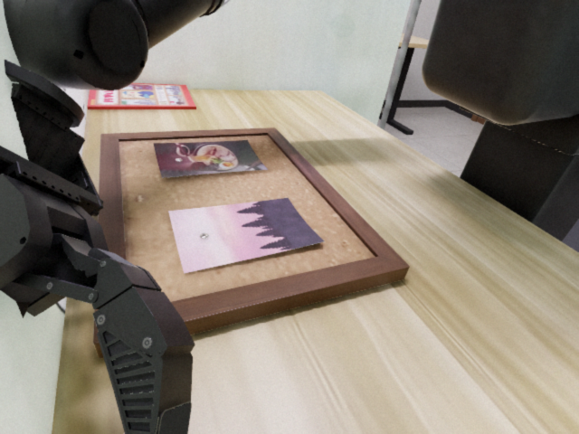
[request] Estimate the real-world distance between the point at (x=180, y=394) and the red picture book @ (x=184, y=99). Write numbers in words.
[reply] Twenty-eight inches
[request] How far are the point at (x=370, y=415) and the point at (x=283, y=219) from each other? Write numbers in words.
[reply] Nine inches
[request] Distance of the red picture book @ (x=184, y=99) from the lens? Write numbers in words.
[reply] Thirty inches
